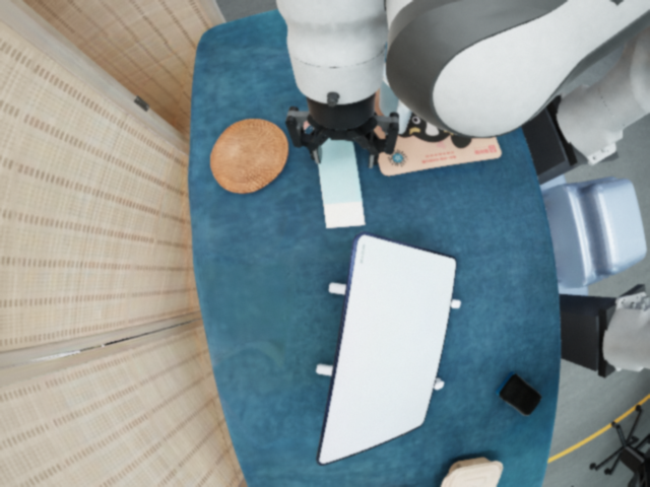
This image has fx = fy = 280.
<question>Depth-wise, which is further back, the white whiteboard at 374,333 or the brown woven round coaster at 251,170?</question>
<answer>The brown woven round coaster</answer>
<question>The black whiteboard eraser at 513,393 is how far from the camera?</question>
<answer>38.6cm</answer>
<question>What's the range from the camera to the surface at 152,28?</question>
<answer>48.8cm</answer>
<question>distance from the black whiteboard eraser at 513,393 to the brown woven round coaster at 251,170?</question>
<answer>63.7cm</answer>
<question>What is the true 3D distance from the surface at 249,156 to the white whiteboard at 374,333?</question>
<answer>37.1cm</answer>
<question>Taking depth into account, what's the distance between the surface at 151,275 and the surface at 152,28?</question>
<answer>64.8cm</answer>
